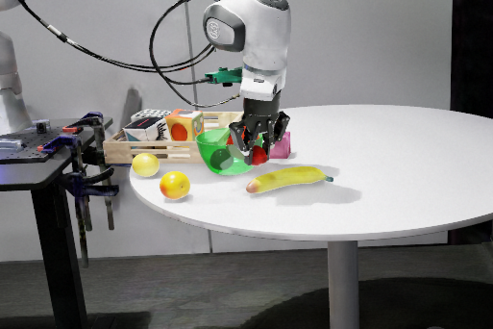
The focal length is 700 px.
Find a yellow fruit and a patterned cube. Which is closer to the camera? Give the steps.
Yellow fruit: at (171, 180), depth ~ 140.0 cm
Patterned cube: at (140, 133), depth ~ 165.8 cm
Compare the depths: 140.0 < 165.8
Closer to the camera: yellow fruit
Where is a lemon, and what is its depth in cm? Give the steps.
Location: (148, 164)
Edges: (131, 164), (159, 164)
Size in pixels = 159 - 131 = 28 px
Physical size ~ 6.0 cm
Distance from the camera = focal length * physical size / size in pixels = 700 * 6.0 / 28 = 150.0 cm
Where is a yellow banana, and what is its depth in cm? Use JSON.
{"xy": [302, 173], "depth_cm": 147.0}
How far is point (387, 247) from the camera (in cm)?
292.4
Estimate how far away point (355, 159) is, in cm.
163.9
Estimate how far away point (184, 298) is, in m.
2.575
